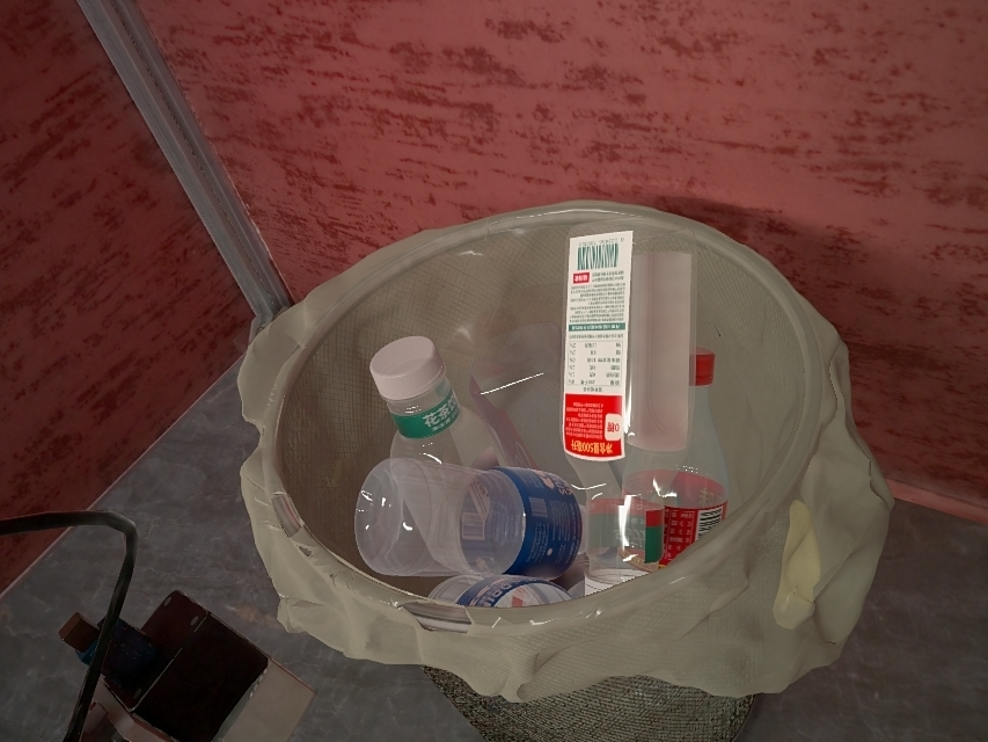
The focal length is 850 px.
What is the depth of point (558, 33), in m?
0.529
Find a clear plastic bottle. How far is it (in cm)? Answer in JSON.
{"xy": [481, 528], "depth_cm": 44.3}
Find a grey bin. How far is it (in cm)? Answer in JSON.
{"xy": [458, 697], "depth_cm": 43.6}
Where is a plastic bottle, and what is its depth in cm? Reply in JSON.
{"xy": [636, 346], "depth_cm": 41.2}
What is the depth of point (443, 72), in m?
0.608
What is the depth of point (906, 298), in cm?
53.1
